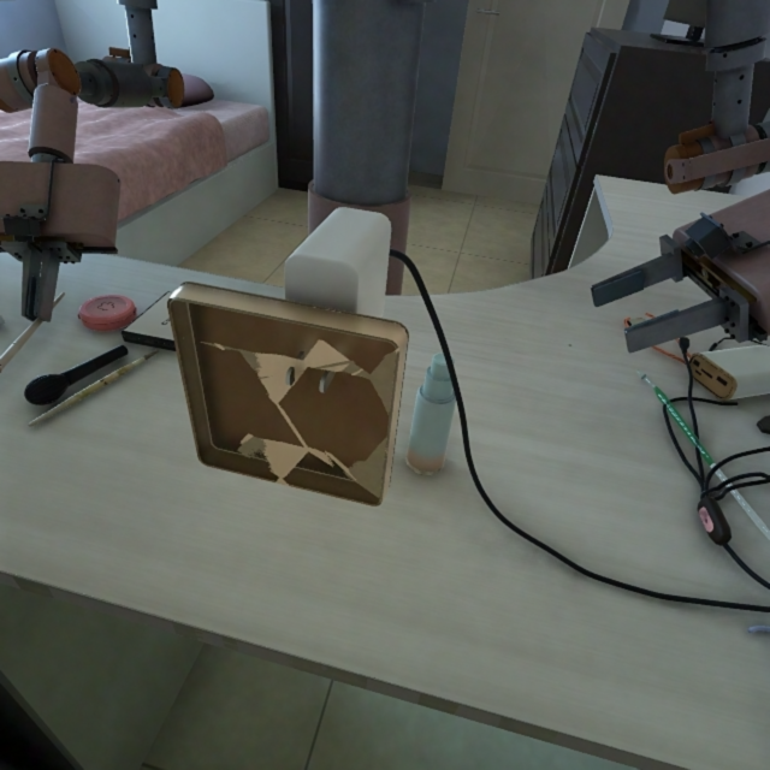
Q1. What does the gold wall socket @ (272, 445) measure across? A rough figure will do. Spell it out.
A1. nine centimetres

Q2. Looking at this photo, what's the depth of the pink round blush case @ (94, 309)? A rough figure will do. Spell it out.
A2. fifty-nine centimetres

